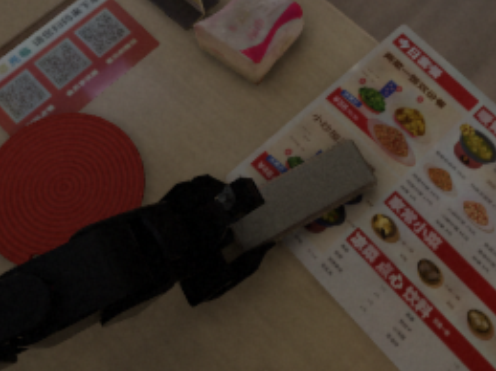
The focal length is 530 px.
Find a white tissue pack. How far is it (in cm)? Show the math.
Location: (263, 39)
Edge pixels: (224, 5), (283, 53)
Size in pixels = √((283 − 224)² + (53 − 5)²) = 76 px
Physical size ≈ 8.8 cm
Distance = focal length × physical size / size in pixels = 530 × 8.8 / 76 = 61.4 cm
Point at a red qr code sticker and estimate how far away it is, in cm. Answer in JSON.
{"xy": [48, 73], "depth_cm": 63.3}
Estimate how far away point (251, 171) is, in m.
0.598
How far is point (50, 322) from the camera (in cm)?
37.7
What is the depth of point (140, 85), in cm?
63.2
